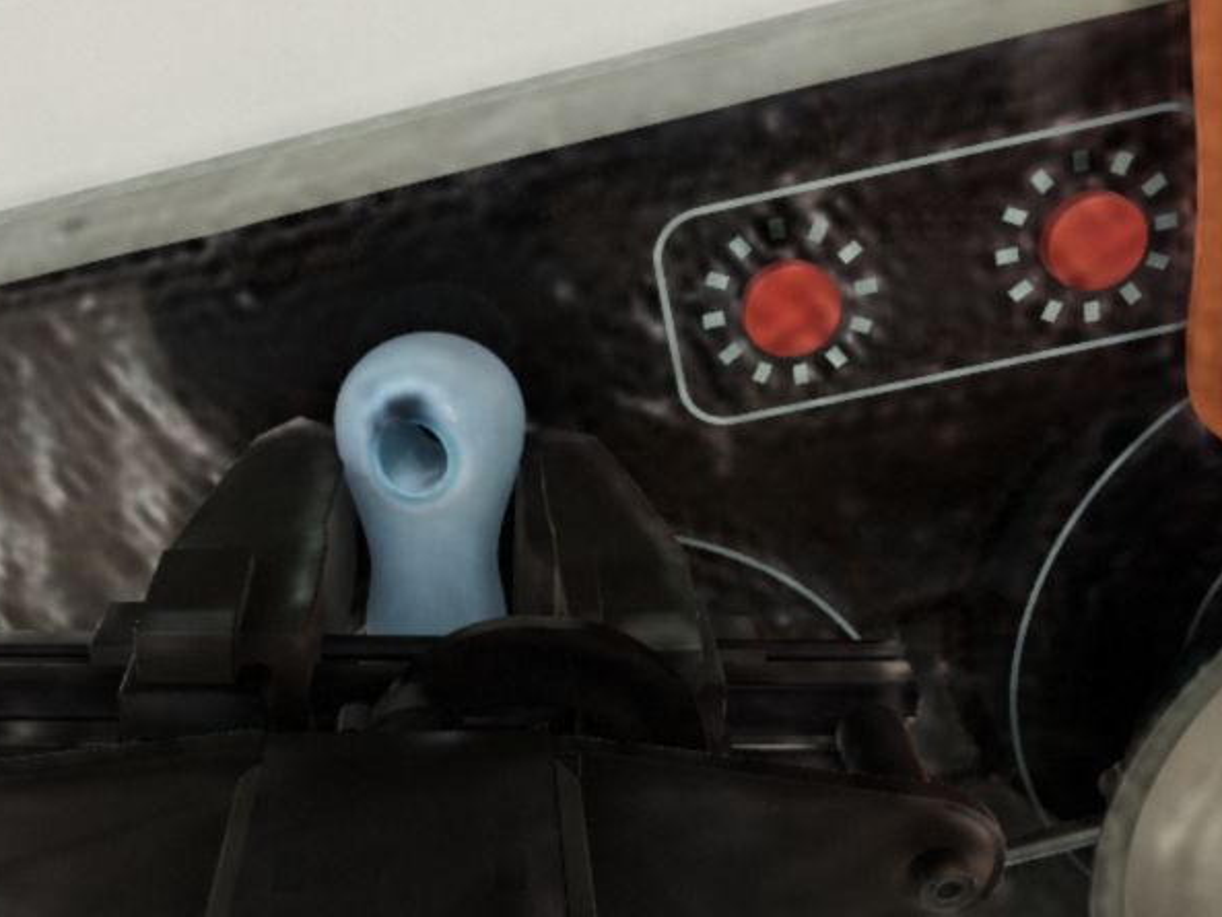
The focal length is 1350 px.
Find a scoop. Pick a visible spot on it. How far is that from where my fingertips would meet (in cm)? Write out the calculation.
Where the fingertips would meet: pixel (433, 502), depth ≈ 17.6 cm
Scoop: pixel (425, 536), depth ≈ 15.9 cm
Ahead = object depth − fingertip depth = 15.9 − 17.6 = -1.7 cm
Right of the fingertips ≈ -0.1 cm
Down from the fingertips ≈ 0.3 cm
Distance = √(ahead² + right² + down²) = √((-1.7)² + (-0.1)² + 0.3²) = 1.7 cm
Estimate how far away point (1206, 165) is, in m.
0.158
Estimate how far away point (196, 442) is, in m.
0.177
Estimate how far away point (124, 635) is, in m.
0.134
